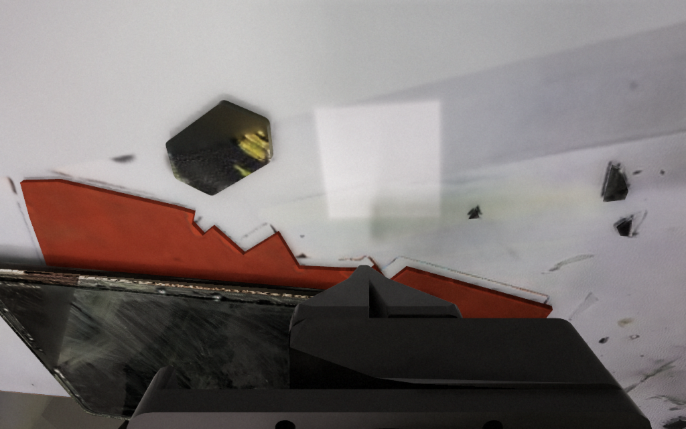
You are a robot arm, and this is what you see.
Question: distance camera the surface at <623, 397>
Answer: 8.6 cm

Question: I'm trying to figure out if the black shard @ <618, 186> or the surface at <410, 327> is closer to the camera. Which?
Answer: The surface at <410, 327>

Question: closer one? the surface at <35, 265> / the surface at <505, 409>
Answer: The surface at <505, 409>

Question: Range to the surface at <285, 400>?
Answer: 8.5 cm

